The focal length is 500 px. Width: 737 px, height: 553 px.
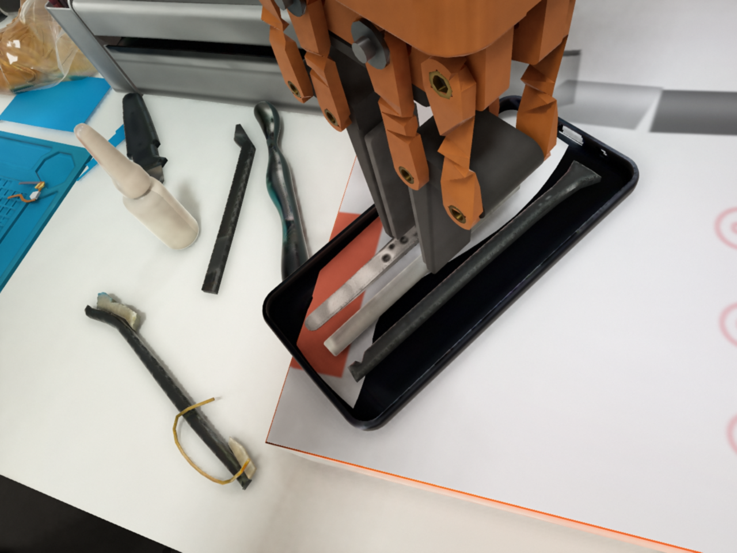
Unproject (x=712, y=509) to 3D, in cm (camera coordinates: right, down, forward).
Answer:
(11.5, 7.8, 16.7)

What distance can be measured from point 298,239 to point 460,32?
0.25 m

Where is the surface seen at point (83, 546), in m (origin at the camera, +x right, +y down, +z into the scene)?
(-0.369, 0.349, 0.645)

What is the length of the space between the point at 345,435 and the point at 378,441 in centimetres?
1.4

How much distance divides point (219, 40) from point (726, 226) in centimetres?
31.7

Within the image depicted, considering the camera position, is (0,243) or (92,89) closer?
(0,243)

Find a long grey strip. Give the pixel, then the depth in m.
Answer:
(396, 284), 0.217 m

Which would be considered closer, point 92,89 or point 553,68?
point 553,68

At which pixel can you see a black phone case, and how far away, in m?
(505, 283), 0.216 m

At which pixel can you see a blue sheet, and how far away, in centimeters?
(75, 95), 44.8 centimeters

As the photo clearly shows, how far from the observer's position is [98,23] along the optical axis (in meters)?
0.36

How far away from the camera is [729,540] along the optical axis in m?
0.16

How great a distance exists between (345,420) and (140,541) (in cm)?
58.5

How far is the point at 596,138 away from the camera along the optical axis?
0.787 ft

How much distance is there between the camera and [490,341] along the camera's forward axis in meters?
0.21

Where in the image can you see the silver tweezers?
[364,274]

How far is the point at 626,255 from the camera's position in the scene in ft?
0.69

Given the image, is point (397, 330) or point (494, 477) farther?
point (397, 330)

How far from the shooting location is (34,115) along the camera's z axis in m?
0.45

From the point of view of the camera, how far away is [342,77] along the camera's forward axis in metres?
0.15

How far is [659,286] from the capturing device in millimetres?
203

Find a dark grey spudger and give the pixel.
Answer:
(528, 216)
